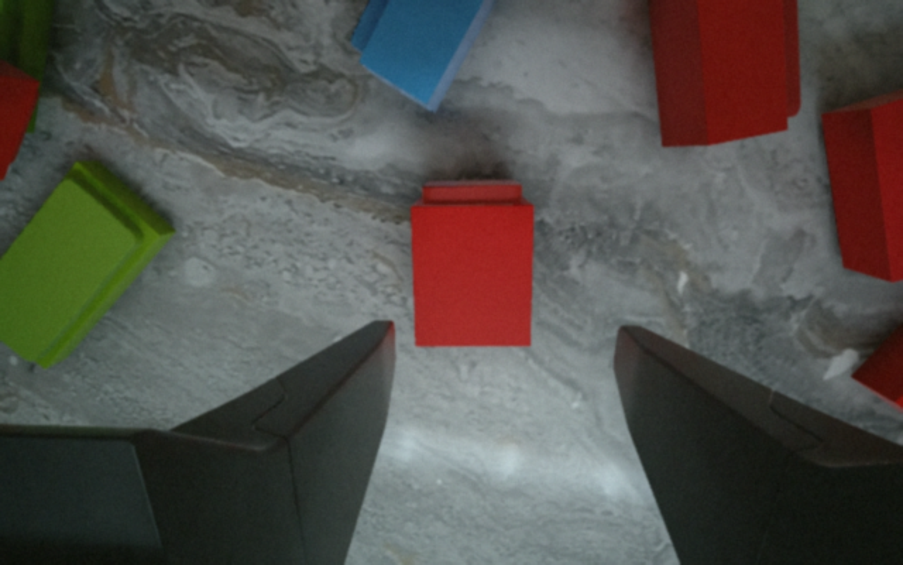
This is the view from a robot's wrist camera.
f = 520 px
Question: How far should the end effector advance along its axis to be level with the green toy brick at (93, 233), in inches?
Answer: about 2 in

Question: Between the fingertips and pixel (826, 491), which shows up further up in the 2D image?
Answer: the fingertips

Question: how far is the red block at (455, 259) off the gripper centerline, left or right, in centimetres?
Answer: left by 1 cm

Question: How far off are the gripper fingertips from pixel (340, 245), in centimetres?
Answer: about 8 cm

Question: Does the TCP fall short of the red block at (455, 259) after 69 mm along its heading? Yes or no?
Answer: no

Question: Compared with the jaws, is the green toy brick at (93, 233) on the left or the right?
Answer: left

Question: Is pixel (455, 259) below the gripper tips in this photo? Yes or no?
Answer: no

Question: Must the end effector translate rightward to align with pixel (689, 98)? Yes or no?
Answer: yes

